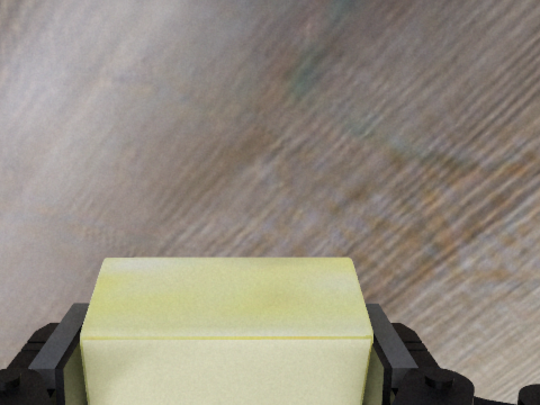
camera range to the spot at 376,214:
8 in
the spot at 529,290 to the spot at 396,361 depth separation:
4 in
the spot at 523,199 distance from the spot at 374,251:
2 in
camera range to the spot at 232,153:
7 in
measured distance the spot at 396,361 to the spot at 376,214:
3 in
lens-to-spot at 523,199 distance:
8 in
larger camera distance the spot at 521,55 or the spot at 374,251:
The spot at 374,251
